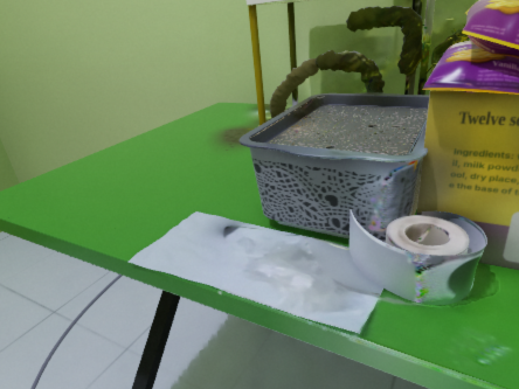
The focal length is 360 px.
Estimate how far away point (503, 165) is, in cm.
29.4
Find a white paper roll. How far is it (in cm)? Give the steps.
Location: (419, 245)
Opposite edges: (351, 257), (480, 258)
Size in the image = √((480 − 351)² + (258 − 257)²) = 129 px
Physical size ≈ 10.7 cm
Distance from the camera = focal length × physical size ÷ size in the image = 360 × 10.7 ÷ 129 = 29.9 cm
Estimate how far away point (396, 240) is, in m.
0.299
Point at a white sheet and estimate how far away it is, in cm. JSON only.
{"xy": [213, 257], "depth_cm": 37.7}
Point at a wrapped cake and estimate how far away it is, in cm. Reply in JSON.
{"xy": [518, 21], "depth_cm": 25.3}
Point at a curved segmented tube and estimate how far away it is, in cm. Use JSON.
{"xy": [375, 80], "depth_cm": 60.1}
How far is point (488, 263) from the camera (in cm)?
33.3
